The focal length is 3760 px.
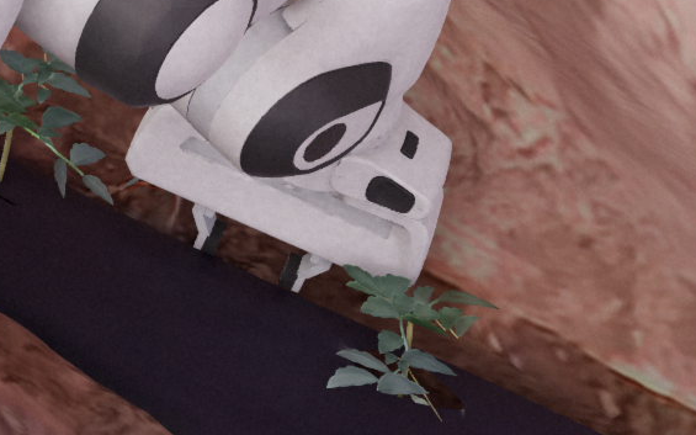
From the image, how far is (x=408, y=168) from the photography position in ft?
7.619

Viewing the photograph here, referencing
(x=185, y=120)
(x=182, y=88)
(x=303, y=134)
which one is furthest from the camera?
(x=185, y=120)

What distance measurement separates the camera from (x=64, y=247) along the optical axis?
2391mm

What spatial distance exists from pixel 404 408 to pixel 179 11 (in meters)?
0.644

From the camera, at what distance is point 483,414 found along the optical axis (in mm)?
2387

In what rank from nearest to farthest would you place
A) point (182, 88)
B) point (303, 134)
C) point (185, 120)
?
point (182, 88), point (303, 134), point (185, 120)

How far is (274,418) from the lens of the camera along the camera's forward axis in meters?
2.353

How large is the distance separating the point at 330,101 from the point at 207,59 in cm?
38.1

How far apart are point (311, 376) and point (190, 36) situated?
617 mm

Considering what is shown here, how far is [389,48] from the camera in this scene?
7.302 ft

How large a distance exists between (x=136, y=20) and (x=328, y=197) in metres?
0.590

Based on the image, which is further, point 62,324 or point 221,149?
point 62,324

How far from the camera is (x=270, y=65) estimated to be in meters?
2.178

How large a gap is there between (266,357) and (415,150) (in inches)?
6.55

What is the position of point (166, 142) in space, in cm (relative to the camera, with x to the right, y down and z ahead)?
(-11.4, -4.7, 235.6)

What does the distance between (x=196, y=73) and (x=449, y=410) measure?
618 mm

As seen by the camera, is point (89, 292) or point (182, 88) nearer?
point (182, 88)

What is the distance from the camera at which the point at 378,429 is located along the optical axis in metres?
2.365

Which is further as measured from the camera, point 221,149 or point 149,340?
point 149,340

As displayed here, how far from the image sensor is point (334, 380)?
231.1 centimetres

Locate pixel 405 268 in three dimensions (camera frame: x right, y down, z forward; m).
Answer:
(0.037, 0.032, 2.376)

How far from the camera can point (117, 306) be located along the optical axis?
7.787 ft

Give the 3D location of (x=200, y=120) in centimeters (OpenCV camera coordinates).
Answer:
(-8.7, -5.7, 220.5)
